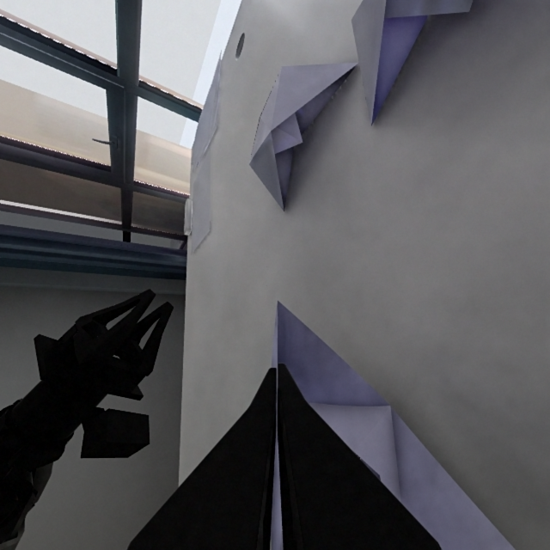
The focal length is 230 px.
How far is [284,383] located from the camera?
81 mm

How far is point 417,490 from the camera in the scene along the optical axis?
0.388 ft

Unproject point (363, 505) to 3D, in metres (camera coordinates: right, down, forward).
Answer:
(0.014, 0.037, 0.037)

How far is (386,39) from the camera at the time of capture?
17.9cm

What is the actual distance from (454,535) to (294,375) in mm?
92

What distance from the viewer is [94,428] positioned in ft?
0.58

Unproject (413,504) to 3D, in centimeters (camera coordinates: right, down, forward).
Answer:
(7.0, 11.7, 11.7)

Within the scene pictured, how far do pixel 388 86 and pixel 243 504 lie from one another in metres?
0.27

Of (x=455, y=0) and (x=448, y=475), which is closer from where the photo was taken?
(x=448, y=475)

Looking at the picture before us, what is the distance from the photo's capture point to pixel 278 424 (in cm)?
8.8

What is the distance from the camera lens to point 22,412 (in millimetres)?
206

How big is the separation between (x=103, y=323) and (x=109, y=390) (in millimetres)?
70

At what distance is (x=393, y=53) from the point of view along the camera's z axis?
0.18 metres

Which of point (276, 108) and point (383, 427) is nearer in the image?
point (383, 427)

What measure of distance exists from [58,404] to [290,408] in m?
0.26

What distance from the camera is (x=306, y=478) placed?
4.2 centimetres

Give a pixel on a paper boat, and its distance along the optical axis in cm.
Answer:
(281, 119), 22.9 cm

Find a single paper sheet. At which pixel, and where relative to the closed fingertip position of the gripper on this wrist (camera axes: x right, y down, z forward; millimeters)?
(199, 190), offset (-250, -327, 658)

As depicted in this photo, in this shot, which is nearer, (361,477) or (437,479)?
(361,477)
